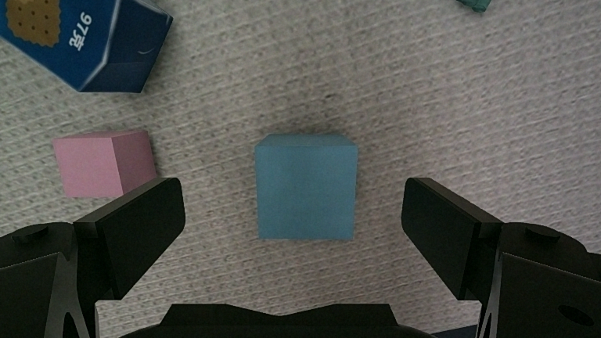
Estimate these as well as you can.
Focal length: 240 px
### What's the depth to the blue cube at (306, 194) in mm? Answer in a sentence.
The camera is 124 mm from the blue cube at (306, 194).

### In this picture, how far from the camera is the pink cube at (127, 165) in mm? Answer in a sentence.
I'd estimate 146 mm.

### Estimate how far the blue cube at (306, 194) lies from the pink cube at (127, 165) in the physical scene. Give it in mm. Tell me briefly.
Around 111 mm.

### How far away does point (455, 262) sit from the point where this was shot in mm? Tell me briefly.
About 62 mm from the camera.

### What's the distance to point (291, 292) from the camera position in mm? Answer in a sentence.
The camera is 197 mm from point (291, 292).

